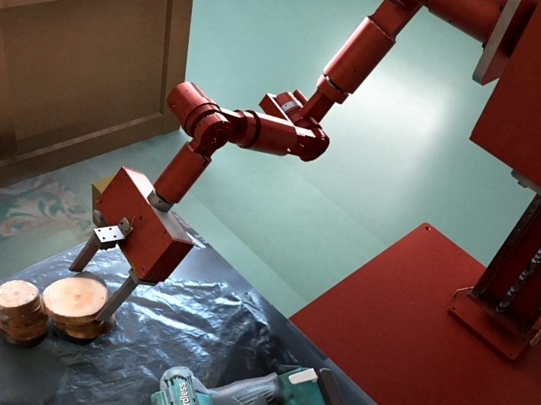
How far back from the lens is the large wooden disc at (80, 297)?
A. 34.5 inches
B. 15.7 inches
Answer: A
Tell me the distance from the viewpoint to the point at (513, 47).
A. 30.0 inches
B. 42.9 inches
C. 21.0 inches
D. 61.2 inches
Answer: A
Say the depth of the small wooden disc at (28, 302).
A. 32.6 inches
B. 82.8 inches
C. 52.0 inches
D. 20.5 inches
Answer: A
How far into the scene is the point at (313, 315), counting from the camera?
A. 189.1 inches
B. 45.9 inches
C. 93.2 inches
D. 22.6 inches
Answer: B
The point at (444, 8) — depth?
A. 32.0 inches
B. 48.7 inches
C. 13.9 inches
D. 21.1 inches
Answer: A
